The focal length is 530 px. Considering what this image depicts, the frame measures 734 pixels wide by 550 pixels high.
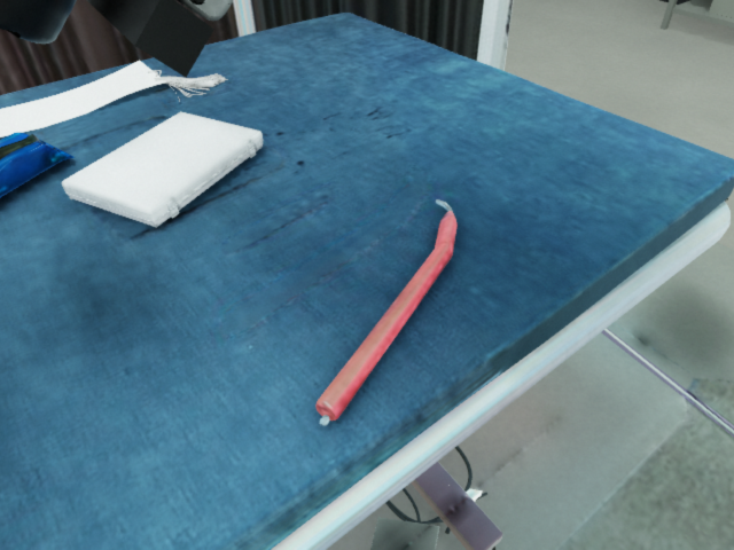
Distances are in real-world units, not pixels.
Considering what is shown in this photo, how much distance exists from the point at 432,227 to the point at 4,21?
10.83 inches

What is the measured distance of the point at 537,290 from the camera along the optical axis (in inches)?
13.47

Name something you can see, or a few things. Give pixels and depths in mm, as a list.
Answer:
- flat white case (142,171): 429 mm
- white bookmark (34,111): 556 mm
- long red stick (445,236): 365 mm

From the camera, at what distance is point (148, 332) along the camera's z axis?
1.066 ft

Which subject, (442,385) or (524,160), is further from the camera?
(524,160)

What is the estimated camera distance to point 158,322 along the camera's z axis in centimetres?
33.1

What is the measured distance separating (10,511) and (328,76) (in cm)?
51.6

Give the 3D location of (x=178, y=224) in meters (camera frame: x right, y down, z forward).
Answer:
(-0.144, -0.039, 0.407)

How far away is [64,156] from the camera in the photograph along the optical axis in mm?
468

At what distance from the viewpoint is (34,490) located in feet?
0.828

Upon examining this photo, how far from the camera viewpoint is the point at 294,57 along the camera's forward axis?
2.166ft

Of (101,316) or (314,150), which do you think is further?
(314,150)

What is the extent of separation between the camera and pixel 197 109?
55.6 centimetres

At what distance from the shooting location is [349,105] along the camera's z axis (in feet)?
1.818

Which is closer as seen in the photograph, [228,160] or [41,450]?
[41,450]

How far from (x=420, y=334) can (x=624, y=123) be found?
0.346m

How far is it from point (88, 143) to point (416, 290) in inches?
14.56

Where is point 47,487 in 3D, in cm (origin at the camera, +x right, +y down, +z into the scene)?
(-15.1, 10.1, 25.3)
